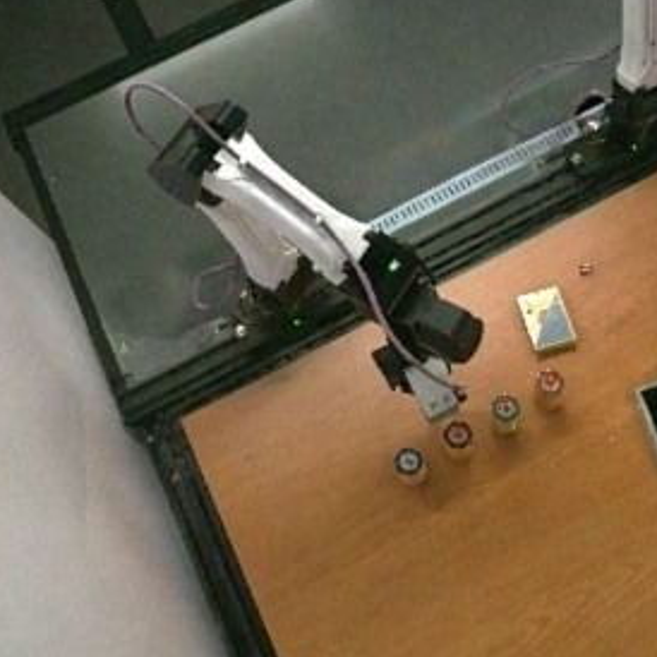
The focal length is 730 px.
Q: distance camera pixel x=245, y=308
A: About 117.6 cm
Q: Find the depth of pixel x=363, y=593.
A: About 99.3 cm
Q: Q: distance between pixel x=320, y=631 and pixel x=214, y=641?
A: About 16.1 cm
Q: Please report the distance between the lens and pixel x=82, y=389.
A: About 108.2 cm
Q: How far is it from pixel x=130, y=392 over to pixel x=617, y=298?
A: About 78.0 cm
Q: distance from camera to pixel x=320, y=631?
A: About 98.3 cm
Q: Roughly how far is pixel x=82, y=389 from pixel x=363, y=593 in the actual scene?
A: About 49.7 cm
Q: Compared with pixel x=214, y=641, is pixel x=130, y=392 closer to the camera? Reply YES or NO.
A: NO
